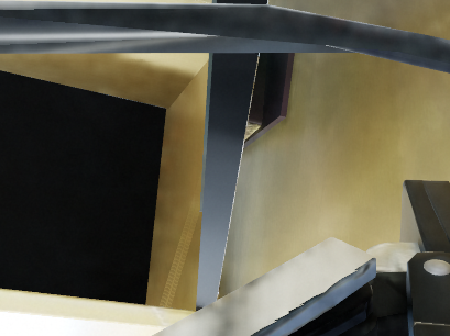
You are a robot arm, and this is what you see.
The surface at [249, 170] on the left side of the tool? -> yes
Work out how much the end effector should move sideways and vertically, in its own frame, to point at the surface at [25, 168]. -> left 20.2 cm; down 10.3 cm
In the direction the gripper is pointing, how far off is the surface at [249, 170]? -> 16.4 cm
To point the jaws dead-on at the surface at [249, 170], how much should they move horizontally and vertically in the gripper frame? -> left 5.4 cm; down 6.4 cm
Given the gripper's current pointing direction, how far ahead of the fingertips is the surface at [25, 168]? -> 25.1 cm
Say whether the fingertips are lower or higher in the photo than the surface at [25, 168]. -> lower
